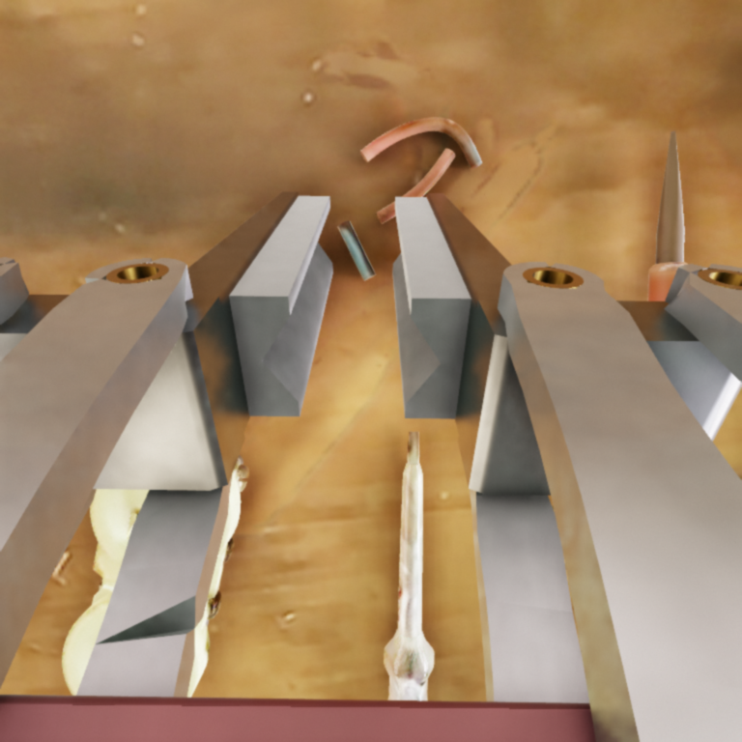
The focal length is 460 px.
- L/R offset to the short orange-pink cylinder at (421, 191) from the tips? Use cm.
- Best guess: 1.5 centimeters to the right.
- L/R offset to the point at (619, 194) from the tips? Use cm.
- Best guess: 6.7 centimeters to the right.
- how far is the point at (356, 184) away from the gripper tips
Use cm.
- 1.7 centimeters from the fingertips.
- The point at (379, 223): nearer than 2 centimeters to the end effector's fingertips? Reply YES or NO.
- YES
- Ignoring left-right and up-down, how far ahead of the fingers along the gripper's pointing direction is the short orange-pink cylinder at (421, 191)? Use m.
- I'd say 0.009 meters.
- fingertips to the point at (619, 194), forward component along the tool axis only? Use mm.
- 12 millimeters ahead.
